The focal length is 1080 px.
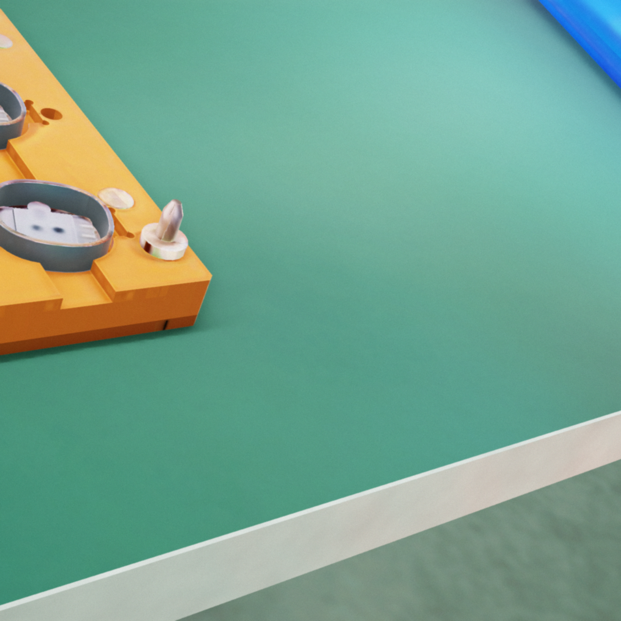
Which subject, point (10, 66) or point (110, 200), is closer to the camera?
point (110, 200)

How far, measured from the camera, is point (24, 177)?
273 mm

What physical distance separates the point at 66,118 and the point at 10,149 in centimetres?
2.4

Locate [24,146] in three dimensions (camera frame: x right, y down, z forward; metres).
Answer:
(-0.073, -0.042, 0.278)

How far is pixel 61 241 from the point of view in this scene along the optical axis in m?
0.252

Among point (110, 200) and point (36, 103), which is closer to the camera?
point (110, 200)

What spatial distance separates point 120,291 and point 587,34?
1.254ft

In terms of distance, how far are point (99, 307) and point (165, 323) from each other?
0.022 meters

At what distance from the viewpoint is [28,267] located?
24.0 cm

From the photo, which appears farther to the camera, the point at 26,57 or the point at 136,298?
the point at 26,57

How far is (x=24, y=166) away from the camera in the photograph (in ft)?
0.892

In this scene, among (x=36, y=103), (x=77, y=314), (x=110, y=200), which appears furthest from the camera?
(x=36, y=103)

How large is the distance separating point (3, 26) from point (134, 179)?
81 millimetres

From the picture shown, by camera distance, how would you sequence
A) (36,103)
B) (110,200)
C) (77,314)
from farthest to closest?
(36,103) → (110,200) → (77,314)

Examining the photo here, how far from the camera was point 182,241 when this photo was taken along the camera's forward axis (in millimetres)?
263

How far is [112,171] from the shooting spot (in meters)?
0.283

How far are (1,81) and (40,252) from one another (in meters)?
0.080

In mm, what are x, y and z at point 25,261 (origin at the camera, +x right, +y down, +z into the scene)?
(-63, -11, 241)

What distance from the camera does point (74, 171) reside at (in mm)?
277

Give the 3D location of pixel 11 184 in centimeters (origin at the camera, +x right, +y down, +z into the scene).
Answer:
(-7.0, -3.0, 25.5)

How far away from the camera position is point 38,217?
0.256m

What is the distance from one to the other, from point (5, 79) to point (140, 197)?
5.9cm

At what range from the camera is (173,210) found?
25.6cm
